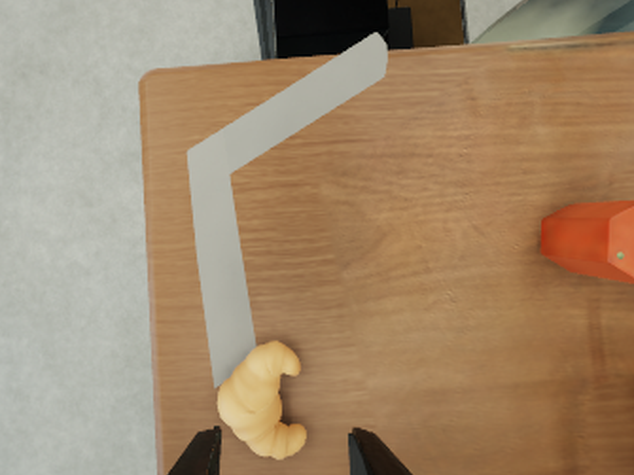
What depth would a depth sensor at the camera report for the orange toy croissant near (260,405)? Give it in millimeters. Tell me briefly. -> 169 mm.
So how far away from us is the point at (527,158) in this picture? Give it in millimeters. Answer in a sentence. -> It's 202 mm away.
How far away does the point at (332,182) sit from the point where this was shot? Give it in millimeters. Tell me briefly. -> About 187 mm from the camera.
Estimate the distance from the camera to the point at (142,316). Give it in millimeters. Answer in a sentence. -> It's roughly 825 mm from the lens.
